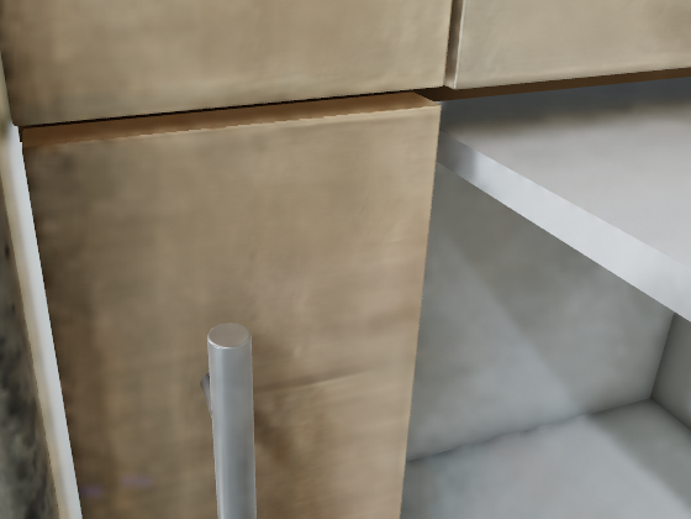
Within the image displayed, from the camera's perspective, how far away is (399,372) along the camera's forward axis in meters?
0.254

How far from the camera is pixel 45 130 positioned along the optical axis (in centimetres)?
17.4

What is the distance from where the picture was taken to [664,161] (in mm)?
226

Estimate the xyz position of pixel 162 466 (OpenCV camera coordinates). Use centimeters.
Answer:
(-6.4, 7.0, 22.9)

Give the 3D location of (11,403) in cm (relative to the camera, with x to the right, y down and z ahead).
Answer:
(-8.3, 3.5, 15.9)

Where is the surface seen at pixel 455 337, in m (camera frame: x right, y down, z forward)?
(0.061, 0.044, 0.415)

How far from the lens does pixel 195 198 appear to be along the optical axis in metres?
0.188

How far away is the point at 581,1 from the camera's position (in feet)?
0.692

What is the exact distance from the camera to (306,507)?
0.267 metres

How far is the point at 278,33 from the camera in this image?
0.174 metres

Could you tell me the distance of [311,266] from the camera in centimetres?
21.6

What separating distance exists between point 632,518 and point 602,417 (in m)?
0.086

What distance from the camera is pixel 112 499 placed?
0.744ft
